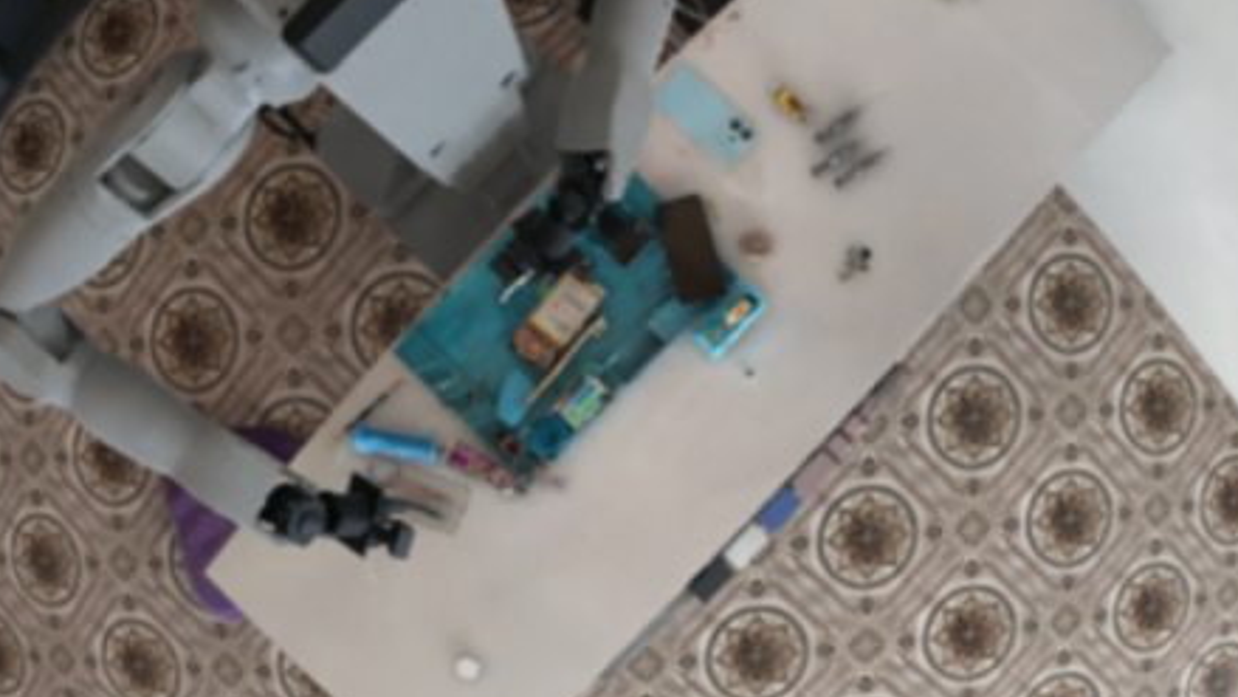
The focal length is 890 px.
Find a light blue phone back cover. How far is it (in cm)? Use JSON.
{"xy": [703, 119], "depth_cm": 132.8}
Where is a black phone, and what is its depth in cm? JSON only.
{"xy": [686, 249], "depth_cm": 132.2}
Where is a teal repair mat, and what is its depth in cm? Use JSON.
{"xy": [441, 334], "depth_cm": 129.8}
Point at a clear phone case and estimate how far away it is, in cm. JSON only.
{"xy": [444, 489], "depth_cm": 131.1}
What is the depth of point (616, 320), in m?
1.330
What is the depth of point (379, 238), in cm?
199.5
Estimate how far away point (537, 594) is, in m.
1.340
